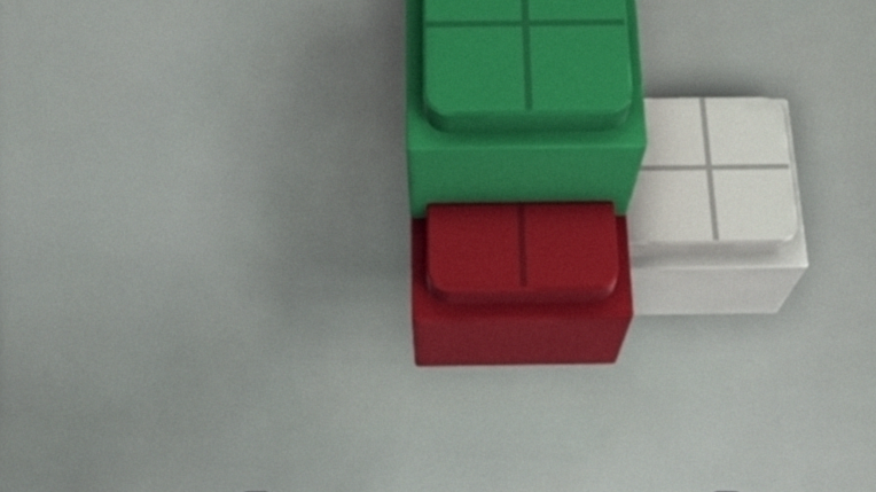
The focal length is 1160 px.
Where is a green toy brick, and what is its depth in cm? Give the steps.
Location: (506, 120)
Edge pixels: (406, 80), (642, 77)
Span in pixels = sqrt((642 - 406)^2 + (80 - 77)^2) = 236 px
Actual span: about 3.1 cm
Depth = focal length * actual span / span in pixels = 1160 * 3.1 / 236 = 15.2 cm
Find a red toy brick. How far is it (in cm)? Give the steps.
Location: (529, 309)
Edge pixels: (411, 284), (631, 281)
Span in pixels = sqrt((631 - 411)^2 + (284 - 281)^2) = 220 px
Actual span: about 3.1 cm
Depth = focal length * actual span / span in pixels = 1160 * 3.1 / 220 = 16.3 cm
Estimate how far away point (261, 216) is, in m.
0.221
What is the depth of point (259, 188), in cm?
21.8
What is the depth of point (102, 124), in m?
0.211
